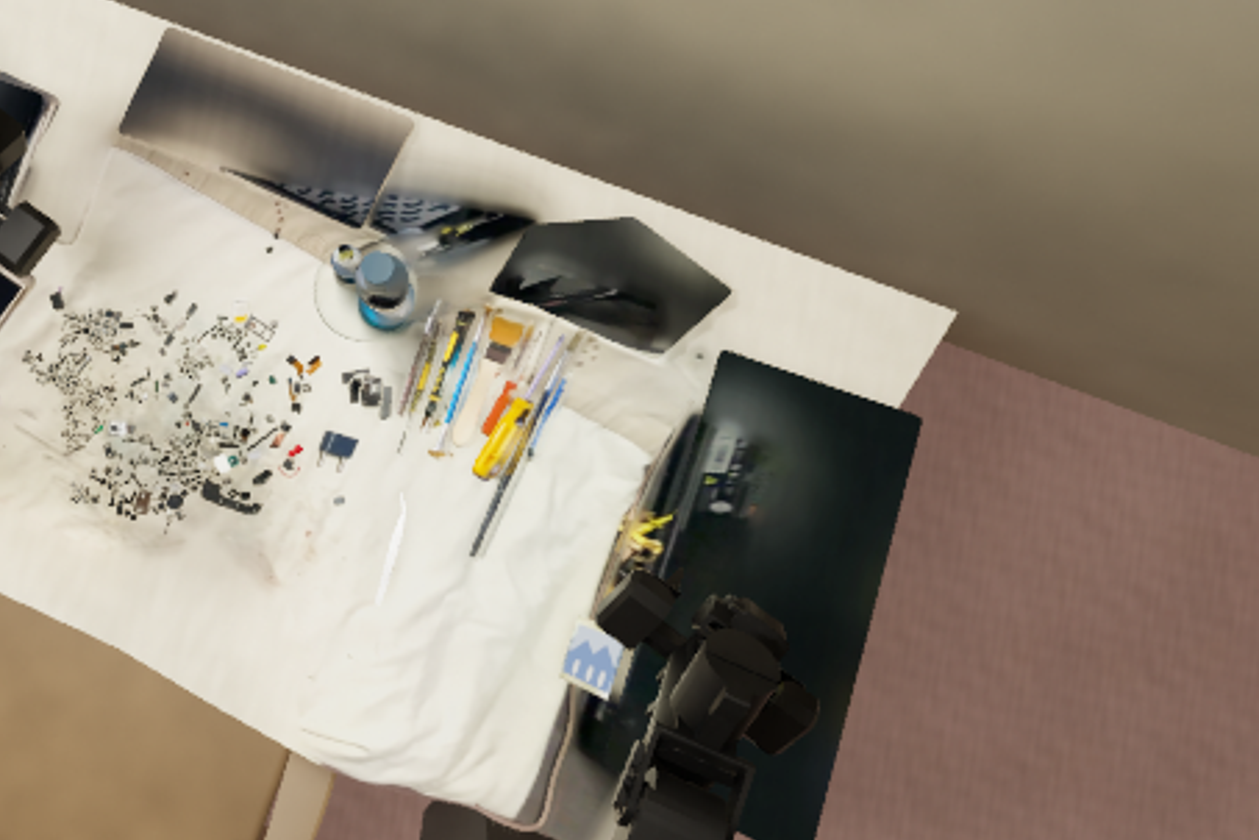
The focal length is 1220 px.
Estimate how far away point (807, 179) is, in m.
1.568
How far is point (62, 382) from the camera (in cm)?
129.7
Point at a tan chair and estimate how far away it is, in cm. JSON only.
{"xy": [193, 796], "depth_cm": 154.6}
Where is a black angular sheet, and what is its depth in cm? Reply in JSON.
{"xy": [612, 257], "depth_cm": 127.4}
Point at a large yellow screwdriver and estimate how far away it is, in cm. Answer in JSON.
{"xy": [496, 454], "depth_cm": 126.5}
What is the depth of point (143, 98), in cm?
131.6
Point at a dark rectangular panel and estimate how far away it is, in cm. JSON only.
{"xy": [187, 107], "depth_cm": 131.4}
